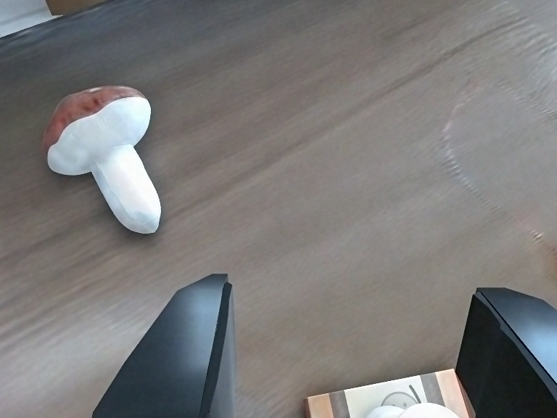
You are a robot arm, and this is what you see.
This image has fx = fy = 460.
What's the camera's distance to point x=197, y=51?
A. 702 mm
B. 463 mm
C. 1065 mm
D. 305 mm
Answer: D.
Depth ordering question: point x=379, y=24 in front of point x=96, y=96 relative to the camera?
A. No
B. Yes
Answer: A.
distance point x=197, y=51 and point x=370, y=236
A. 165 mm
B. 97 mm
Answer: A.
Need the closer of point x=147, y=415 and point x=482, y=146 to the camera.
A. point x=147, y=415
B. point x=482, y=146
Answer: A.
